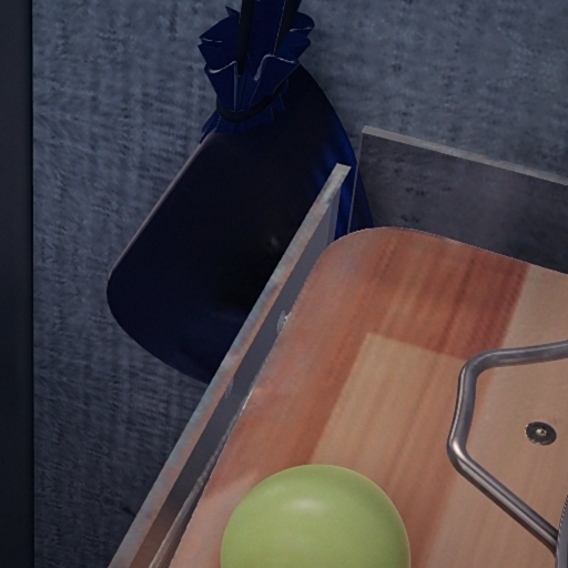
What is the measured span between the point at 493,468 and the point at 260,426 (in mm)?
50

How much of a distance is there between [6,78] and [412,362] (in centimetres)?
15.4

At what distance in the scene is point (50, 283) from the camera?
0.467 metres

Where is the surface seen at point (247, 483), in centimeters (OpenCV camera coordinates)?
(-0.7, 4.1, 31.0)

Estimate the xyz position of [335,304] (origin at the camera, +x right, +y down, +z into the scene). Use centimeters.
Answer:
(1.2, 0.5, 35.4)

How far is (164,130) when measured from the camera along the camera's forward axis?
0.421 meters

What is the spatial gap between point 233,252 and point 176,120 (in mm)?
52

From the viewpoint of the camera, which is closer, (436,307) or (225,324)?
(436,307)

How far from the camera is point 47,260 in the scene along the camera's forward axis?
0.462 metres

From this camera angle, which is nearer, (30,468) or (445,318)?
(445,318)

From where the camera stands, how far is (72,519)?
20.76 inches

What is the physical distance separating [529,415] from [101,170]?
0.529 ft

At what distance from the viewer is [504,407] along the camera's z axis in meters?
0.333

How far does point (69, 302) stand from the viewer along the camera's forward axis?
1.538 feet

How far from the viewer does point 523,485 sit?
316mm

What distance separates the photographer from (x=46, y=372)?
1.606 ft
